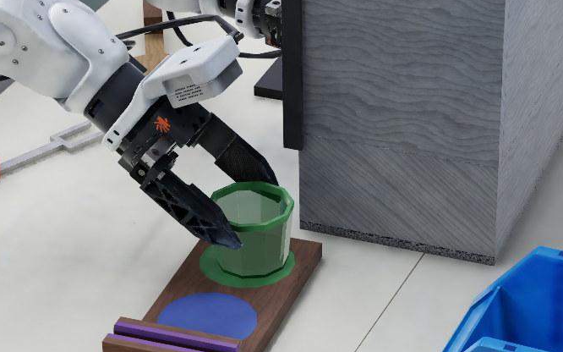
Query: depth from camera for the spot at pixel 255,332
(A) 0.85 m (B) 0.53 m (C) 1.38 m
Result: (C) 1.38 m
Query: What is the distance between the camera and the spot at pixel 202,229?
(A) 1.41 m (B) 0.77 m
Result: (A) 1.41 m
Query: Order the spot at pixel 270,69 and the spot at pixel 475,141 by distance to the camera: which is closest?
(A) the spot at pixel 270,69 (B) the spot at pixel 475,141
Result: (B) the spot at pixel 475,141
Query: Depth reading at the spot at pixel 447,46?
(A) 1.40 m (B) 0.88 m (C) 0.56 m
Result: (A) 1.40 m
